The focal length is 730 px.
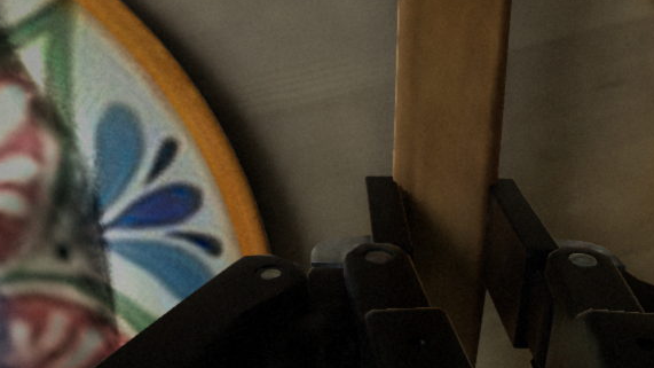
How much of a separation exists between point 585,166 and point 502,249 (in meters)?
0.076

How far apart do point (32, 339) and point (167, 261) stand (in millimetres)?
49

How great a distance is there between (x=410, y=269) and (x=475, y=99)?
0.175 feet

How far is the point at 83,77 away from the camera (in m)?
0.190

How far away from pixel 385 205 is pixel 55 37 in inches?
3.93

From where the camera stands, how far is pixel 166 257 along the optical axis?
7.85 inches

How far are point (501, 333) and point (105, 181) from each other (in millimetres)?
124

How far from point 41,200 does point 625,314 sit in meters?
0.159

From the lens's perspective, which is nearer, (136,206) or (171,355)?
(171,355)

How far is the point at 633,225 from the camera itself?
0.710ft

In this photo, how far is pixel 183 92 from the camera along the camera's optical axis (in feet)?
0.622

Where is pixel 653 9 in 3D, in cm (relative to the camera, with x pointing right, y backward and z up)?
(9.3, -20.6, 5.0)

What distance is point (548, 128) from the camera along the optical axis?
211 millimetres

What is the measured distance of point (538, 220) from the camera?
0.146 metres

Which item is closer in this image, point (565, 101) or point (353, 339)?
point (353, 339)

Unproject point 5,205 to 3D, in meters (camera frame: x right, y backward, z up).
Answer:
(-0.091, -0.205, -0.006)

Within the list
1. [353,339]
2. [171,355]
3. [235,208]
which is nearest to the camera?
[171,355]

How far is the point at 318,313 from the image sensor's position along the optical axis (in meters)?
0.119

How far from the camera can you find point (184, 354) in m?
0.098

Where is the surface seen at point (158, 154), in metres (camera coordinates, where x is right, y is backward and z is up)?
(-0.045, -0.193, 0.008)

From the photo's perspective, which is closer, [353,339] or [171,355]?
[171,355]

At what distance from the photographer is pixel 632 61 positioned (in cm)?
20.8

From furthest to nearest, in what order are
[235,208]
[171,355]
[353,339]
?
[235,208], [353,339], [171,355]
